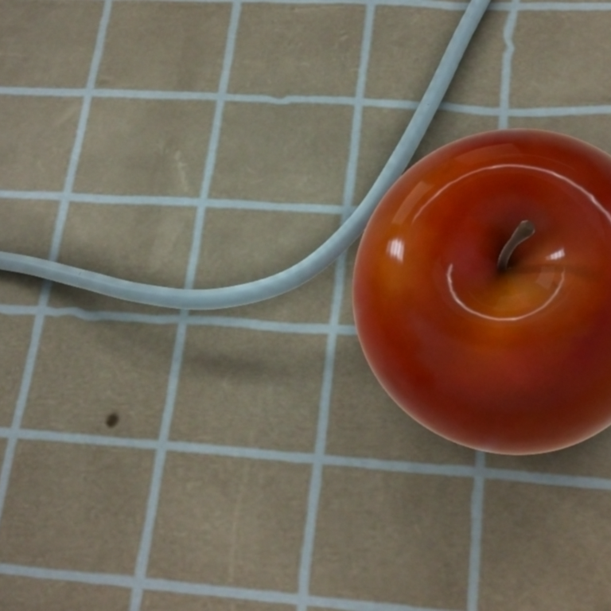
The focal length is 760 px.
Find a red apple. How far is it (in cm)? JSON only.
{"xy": [474, 331], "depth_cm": 15.8}
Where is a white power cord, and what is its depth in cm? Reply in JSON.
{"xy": [87, 279], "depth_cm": 23.0}
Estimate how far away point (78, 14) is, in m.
0.273
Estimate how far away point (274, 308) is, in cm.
23.6
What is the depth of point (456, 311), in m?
0.160
